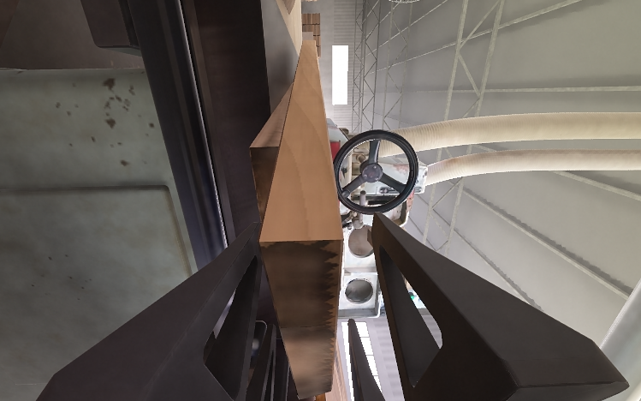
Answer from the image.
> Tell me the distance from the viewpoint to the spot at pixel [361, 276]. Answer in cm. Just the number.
104.4
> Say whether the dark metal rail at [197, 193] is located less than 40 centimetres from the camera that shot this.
yes
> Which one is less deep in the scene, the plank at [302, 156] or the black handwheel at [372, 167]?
plank
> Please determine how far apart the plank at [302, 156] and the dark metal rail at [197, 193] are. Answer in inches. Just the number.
5.2
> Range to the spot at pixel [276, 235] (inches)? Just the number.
2.5
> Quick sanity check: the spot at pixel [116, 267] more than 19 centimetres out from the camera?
yes
